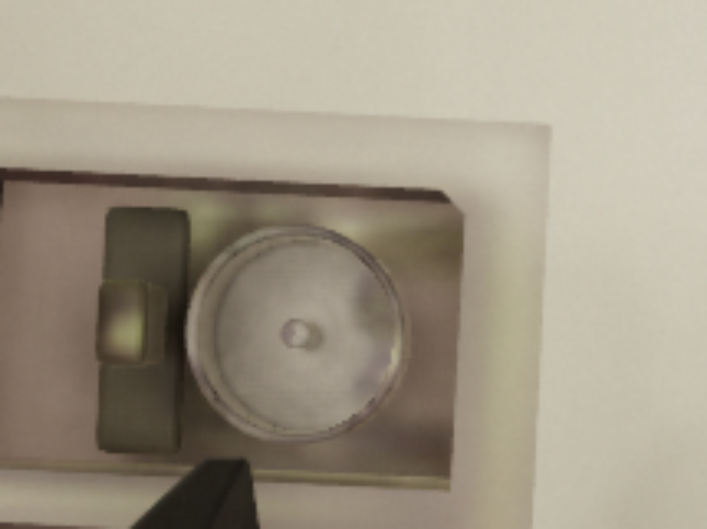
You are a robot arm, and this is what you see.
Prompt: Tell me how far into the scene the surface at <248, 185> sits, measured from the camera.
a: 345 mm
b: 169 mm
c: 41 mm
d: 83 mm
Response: b

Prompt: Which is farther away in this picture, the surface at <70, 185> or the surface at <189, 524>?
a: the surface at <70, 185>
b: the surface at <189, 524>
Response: a

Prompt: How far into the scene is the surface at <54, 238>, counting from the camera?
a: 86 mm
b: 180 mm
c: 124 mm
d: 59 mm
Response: b

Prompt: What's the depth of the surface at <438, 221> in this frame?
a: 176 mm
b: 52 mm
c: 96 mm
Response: a

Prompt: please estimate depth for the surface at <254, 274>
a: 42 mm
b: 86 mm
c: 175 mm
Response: c

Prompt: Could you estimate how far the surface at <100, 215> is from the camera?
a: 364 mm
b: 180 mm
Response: b

